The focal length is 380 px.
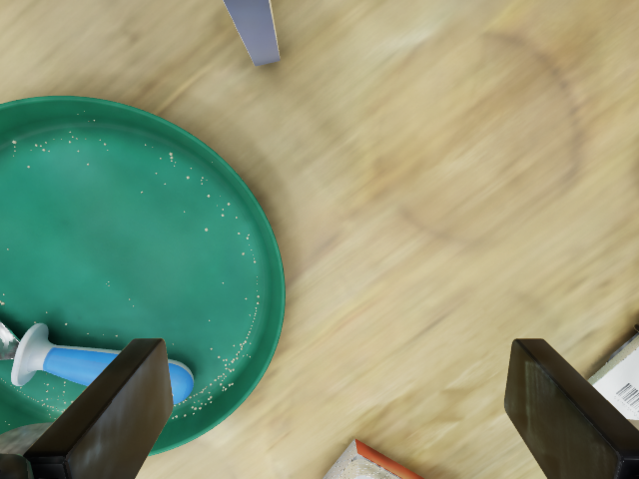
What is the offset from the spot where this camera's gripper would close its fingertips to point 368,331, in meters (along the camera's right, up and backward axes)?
(0.025, -0.025, -0.117)

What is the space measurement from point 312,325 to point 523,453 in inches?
6.70

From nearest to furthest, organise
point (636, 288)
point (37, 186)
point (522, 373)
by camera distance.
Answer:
point (522, 373) → point (37, 186) → point (636, 288)

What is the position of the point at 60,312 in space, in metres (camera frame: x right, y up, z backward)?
(-0.137, -0.039, -0.208)

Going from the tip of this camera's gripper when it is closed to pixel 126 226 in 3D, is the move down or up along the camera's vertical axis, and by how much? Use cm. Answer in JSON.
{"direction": "up", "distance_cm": 3.7}

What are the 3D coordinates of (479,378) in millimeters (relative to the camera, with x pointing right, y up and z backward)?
(101, -87, -237)

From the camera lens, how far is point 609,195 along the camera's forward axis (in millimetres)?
215

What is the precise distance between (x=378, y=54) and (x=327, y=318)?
0.146 m

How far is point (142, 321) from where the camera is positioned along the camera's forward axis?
21.2 cm

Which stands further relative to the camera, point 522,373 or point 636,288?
point 636,288

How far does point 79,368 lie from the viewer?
196mm

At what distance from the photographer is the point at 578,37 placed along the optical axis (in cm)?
19.6

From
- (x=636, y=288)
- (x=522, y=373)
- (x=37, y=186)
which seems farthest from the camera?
(x=636, y=288)

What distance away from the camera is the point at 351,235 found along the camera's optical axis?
0.213m

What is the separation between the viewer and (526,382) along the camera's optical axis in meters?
0.086

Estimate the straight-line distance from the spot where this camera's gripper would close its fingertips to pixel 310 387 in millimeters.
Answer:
137

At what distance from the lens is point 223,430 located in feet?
0.775

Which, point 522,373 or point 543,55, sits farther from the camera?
point 543,55

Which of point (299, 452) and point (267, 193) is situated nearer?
point (267, 193)

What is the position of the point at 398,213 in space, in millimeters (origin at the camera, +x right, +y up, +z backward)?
(44, 15, -212)

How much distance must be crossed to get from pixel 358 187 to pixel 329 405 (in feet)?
0.442

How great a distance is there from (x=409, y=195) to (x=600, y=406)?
5.99 inches

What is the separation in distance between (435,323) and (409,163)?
0.097m

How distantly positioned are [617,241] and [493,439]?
0.146 metres

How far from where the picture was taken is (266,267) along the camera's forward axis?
21.0cm

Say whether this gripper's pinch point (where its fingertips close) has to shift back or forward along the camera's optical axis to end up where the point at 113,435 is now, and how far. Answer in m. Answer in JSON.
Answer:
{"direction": "back", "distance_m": 0.037}

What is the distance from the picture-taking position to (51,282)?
205mm
